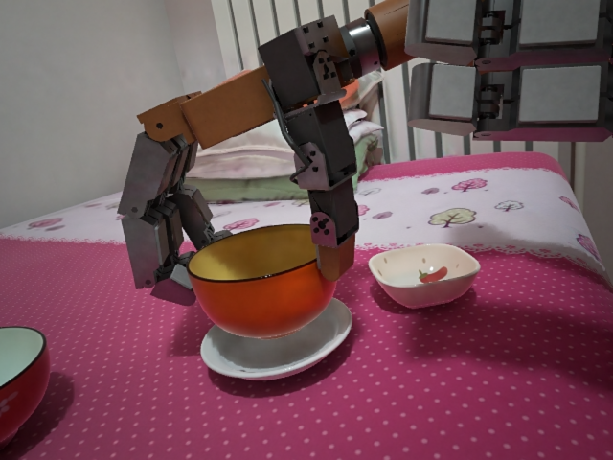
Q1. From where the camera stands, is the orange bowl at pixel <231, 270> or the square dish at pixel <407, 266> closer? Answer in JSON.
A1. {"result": "orange bowl"}

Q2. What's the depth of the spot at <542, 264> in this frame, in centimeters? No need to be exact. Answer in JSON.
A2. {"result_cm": 49}

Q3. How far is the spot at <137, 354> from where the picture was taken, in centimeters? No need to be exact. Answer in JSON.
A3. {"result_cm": 43}

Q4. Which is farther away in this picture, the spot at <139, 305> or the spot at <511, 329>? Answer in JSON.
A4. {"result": "spot at <139, 305>"}

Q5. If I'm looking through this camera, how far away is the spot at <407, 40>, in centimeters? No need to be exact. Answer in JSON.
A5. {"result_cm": 21}

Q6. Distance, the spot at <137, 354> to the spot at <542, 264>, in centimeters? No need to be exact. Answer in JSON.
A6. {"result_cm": 46}

